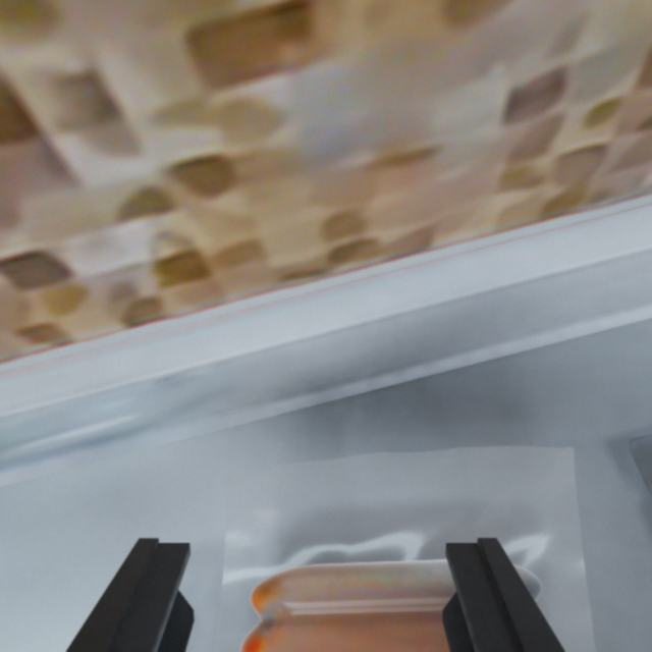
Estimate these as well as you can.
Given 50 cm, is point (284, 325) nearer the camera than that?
Yes.
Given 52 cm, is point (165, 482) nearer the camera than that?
Yes.
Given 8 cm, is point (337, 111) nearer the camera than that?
No.
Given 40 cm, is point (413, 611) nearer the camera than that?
Yes.
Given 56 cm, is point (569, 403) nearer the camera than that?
Yes.
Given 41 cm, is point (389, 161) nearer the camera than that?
Yes.
